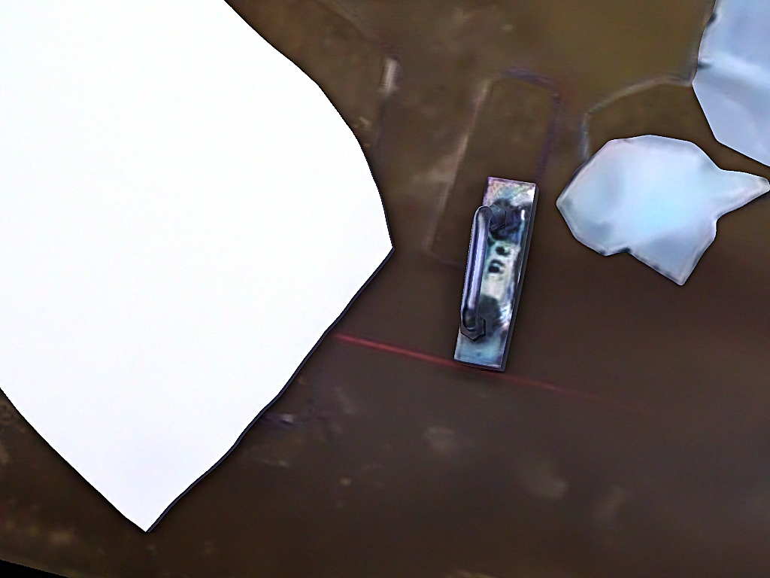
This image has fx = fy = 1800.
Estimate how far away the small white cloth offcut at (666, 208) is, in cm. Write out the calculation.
Physical span: about 15.3 cm
Edge pixels: (580, 166), (715, 232)
Span in pixels = sqrt((715 - 580)^2 + (232 - 166)^2) = 150 px
Depth = focal length * physical span / span in pixels = 1800 * 15.3 / 150 = 183.6 cm
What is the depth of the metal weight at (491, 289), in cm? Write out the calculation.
Physical span: about 19.4 cm
Edge pixels: (479, 367), (510, 179)
Span in pixels = sqrt((510 - 479)^2 + (367 - 179)^2) = 191 px
Depth = focal length * physical span / span in pixels = 1800 * 19.4 / 191 = 182.8 cm
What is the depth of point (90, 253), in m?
1.928
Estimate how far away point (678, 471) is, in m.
1.747
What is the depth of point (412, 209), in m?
1.865
